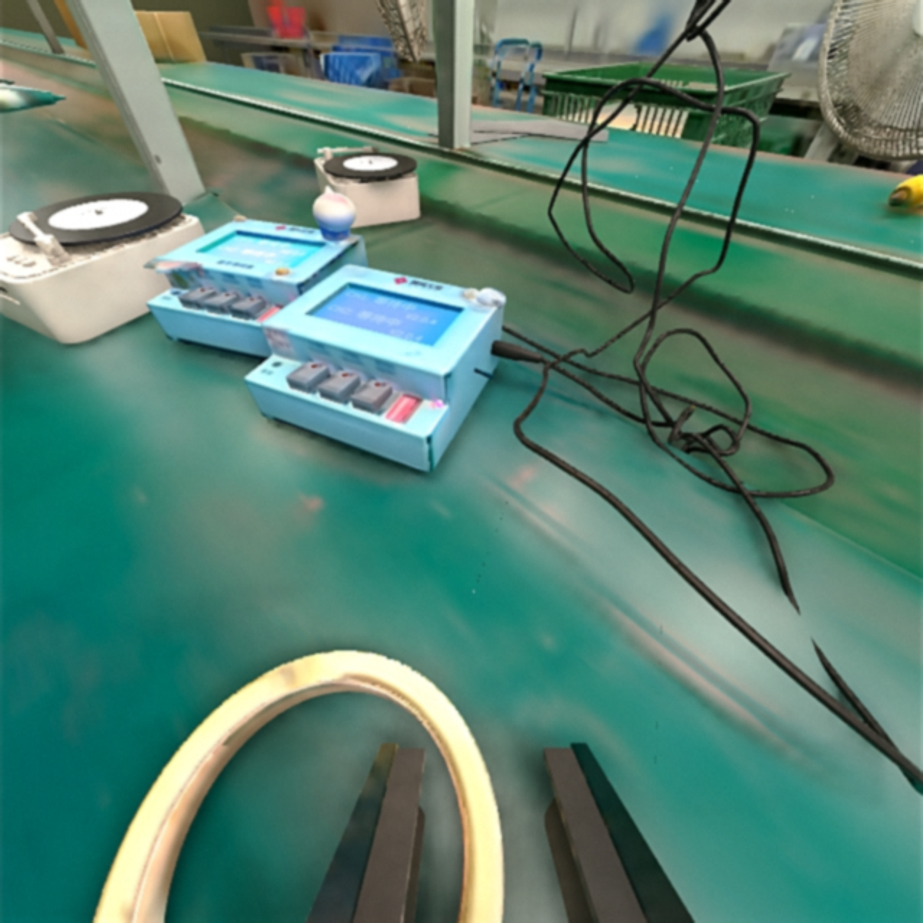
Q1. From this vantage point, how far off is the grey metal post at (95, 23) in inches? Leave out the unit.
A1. 12.9

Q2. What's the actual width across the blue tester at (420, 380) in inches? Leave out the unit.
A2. 4.4

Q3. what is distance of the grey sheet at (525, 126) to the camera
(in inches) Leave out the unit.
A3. 30.7

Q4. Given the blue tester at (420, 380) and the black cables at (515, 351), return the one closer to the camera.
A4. blue tester

